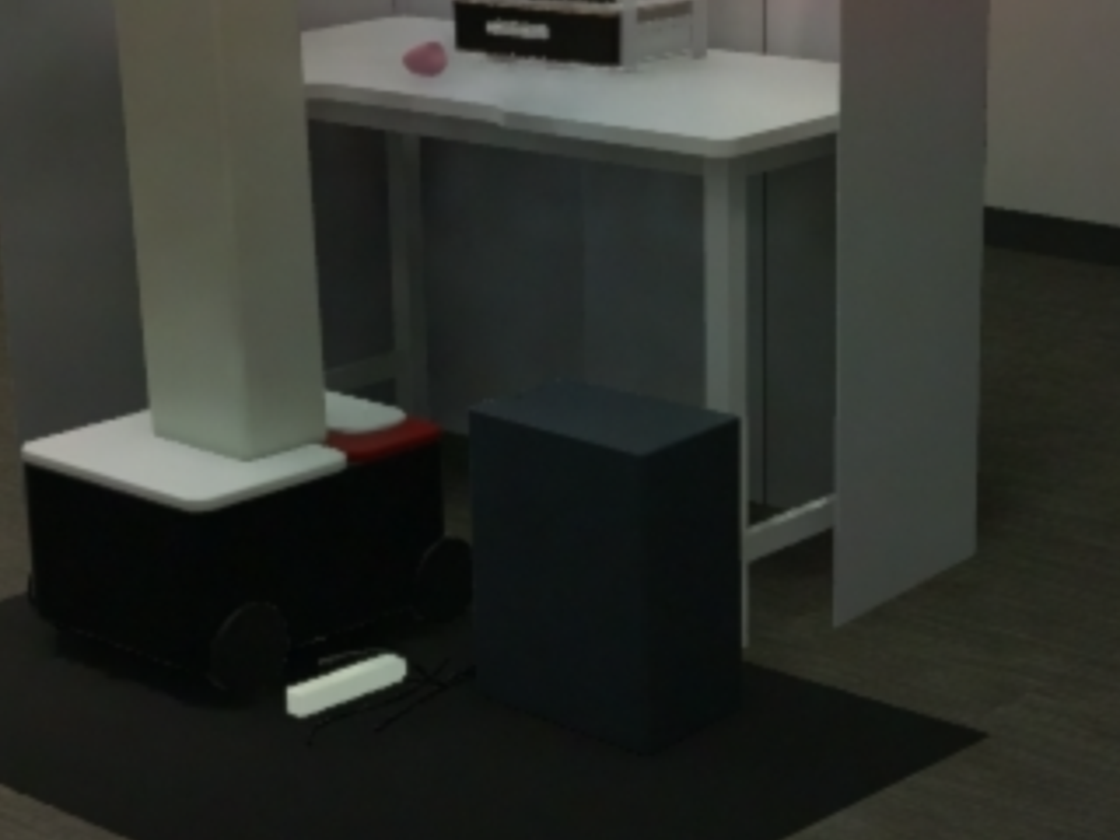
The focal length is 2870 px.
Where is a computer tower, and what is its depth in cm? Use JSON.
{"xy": [624, 659], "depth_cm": 369.3}
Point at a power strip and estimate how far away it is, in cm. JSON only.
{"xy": [313, 698], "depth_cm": 387.2}
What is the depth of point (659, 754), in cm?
372.2
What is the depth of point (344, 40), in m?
4.725
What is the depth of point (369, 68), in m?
4.442
